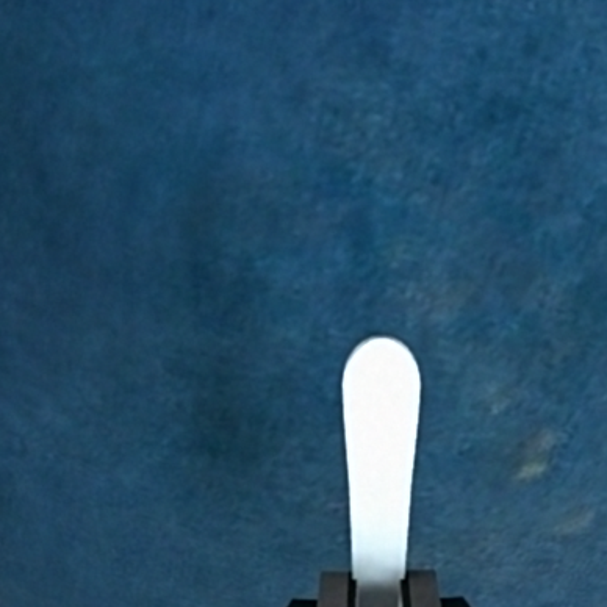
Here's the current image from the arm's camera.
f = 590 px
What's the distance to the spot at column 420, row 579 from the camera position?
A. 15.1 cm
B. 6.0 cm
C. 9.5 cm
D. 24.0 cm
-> C.
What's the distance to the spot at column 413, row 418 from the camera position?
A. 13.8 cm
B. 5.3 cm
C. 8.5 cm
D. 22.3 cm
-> C.
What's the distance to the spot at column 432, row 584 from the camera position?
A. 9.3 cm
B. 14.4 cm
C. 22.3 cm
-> A.
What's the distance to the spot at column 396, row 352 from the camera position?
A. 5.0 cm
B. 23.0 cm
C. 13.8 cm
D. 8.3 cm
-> D.
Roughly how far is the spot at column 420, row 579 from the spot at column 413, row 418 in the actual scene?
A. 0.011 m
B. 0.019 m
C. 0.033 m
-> C.
